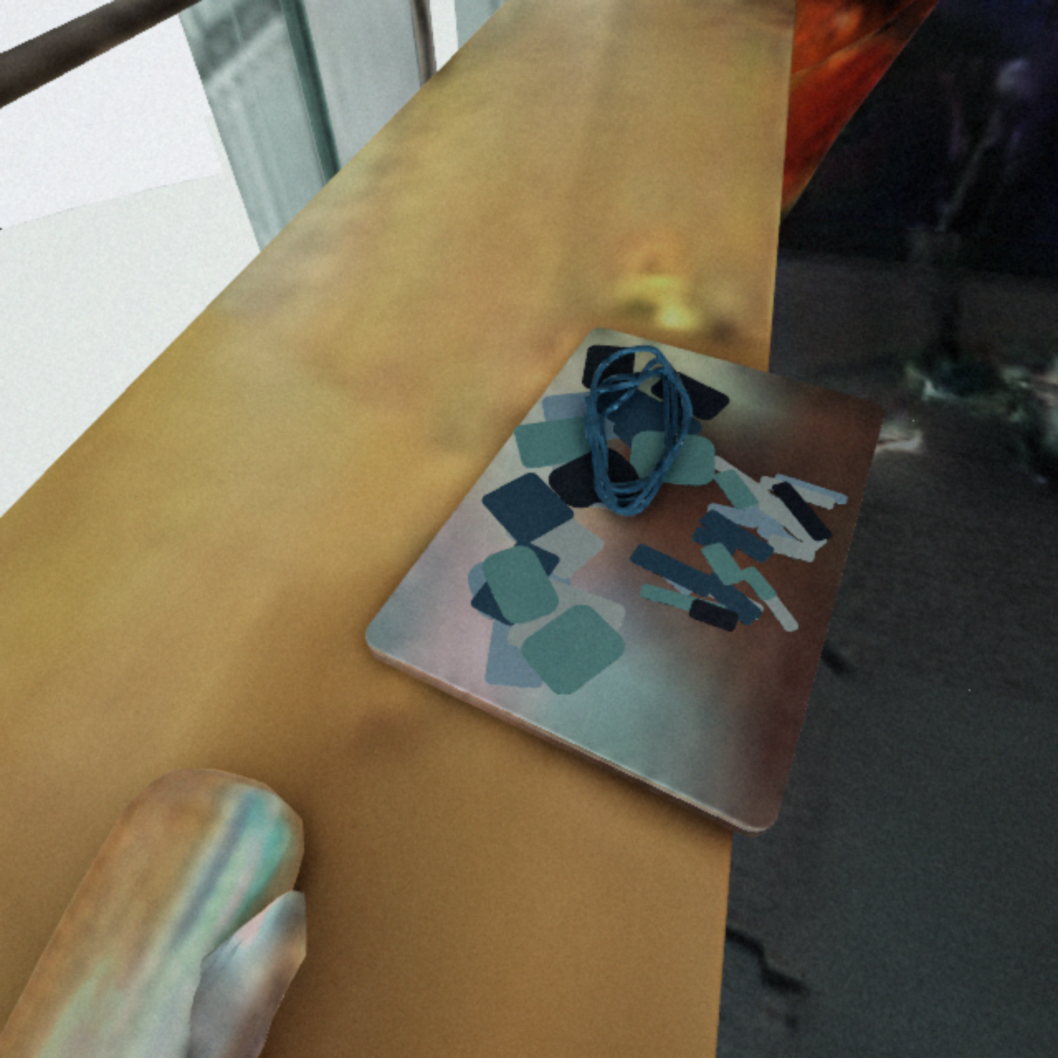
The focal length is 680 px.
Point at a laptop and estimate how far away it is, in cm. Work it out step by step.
Location: (726, 597)
Edges: (489, 465), (827, 628)
Size in the image = sqrt((827 - 489)**2 + (628 - 465)**2) = 375 px
True size ~ 21.7 cm
Distance from the camera = focal length * true size / size in the image = 680 * 21.7 / 375 = 39.3 cm
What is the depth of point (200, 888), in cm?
24.2
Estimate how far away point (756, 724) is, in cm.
32.1
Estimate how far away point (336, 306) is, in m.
0.571
